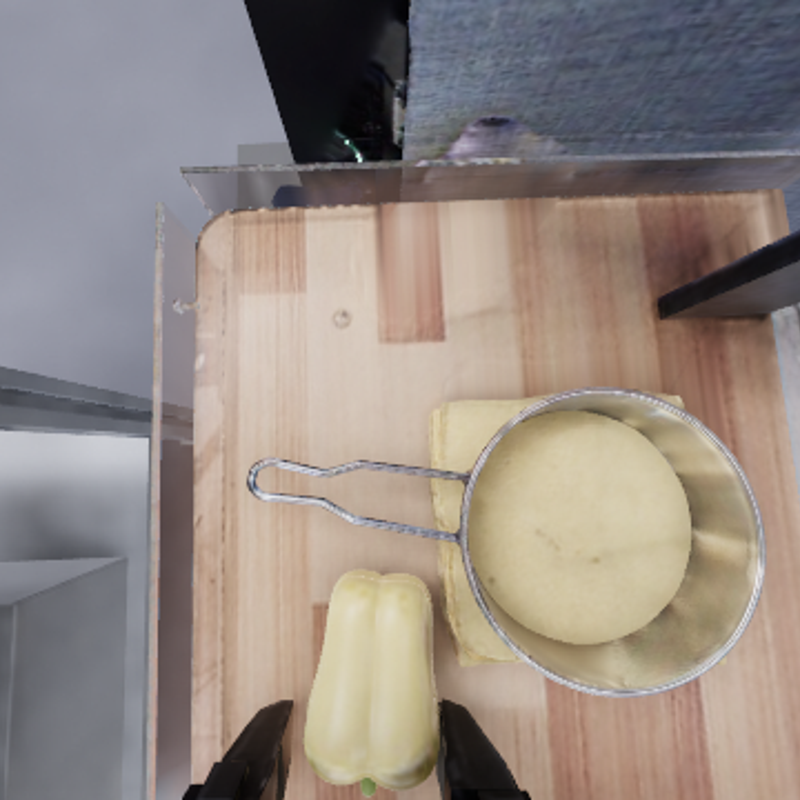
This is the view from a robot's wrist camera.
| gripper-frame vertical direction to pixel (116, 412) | up |
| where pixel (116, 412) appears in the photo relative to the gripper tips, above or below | above |
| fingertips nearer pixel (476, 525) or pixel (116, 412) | pixel (476, 525) |
